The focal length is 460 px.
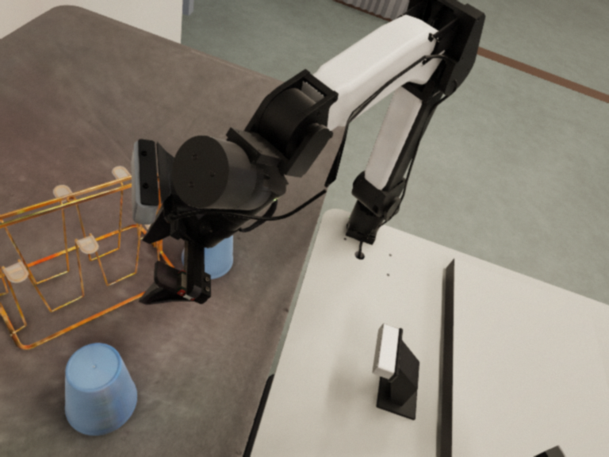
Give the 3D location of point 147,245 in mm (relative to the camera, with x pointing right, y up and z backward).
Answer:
(-256, -28, -741)

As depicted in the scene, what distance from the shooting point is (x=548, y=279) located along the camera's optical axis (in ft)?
6.669

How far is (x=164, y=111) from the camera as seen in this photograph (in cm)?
96.4

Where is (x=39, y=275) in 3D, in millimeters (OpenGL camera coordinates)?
(-386, -69, -663)

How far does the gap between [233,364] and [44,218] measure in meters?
0.385

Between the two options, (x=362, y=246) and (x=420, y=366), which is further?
(x=362, y=246)

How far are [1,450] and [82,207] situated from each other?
37.4cm

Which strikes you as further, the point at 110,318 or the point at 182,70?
the point at 182,70

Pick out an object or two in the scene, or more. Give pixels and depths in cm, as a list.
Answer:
- gold wire cup rack [86, 244]: 55.3 cm

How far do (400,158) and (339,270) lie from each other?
0.772 ft

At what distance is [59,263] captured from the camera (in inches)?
26.88

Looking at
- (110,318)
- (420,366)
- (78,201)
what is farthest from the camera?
(420,366)

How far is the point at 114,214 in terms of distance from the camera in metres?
0.764

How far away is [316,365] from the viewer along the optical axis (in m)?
0.682

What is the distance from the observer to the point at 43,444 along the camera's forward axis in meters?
0.532

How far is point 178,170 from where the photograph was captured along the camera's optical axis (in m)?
0.393

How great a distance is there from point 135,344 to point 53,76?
0.640 m

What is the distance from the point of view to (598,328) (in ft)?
2.865
